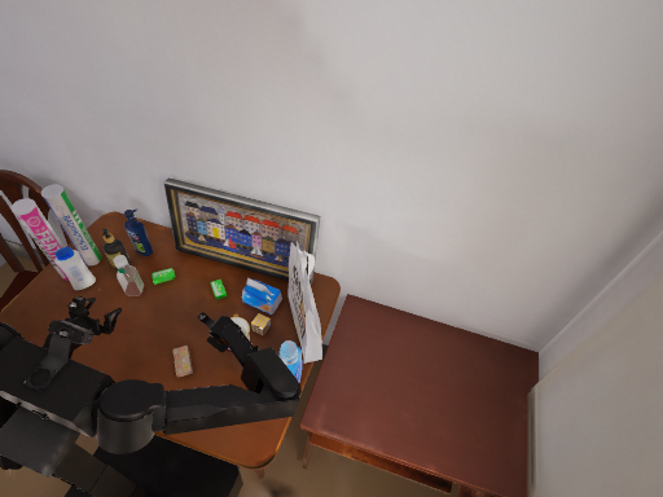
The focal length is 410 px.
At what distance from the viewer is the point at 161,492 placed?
1660mm

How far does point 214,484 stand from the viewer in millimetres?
1691

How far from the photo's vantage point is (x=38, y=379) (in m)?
0.903

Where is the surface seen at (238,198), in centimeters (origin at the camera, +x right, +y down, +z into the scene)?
(-35.0, -18.9, 154.6)

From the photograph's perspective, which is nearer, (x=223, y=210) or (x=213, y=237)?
(x=223, y=210)

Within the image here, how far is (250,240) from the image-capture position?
1667mm

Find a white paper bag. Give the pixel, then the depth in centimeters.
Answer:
[310, 344], 142.8 centimeters

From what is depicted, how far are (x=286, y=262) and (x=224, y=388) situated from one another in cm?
73.9

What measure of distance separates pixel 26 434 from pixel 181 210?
36.76 inches

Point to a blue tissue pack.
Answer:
[257, 295]

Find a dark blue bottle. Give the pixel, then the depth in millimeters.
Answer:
(137, 242), 1702 millimeters

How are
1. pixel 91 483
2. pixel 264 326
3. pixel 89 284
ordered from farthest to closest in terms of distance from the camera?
1. pixel 89 284
2. pixel 264 326
3. pixel 91 483

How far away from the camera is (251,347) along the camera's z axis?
1.181 m

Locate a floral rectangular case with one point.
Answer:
(181,355)

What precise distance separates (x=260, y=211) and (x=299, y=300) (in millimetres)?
366

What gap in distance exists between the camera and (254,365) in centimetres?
109.9

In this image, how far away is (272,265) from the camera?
1.729m

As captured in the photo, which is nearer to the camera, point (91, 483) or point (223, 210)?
point (91, 483)

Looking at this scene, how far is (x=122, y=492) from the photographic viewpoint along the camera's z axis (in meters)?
1.287

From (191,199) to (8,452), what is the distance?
0.969 m

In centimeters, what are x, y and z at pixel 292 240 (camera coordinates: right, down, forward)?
(-15.5, -3.3, 160.8)
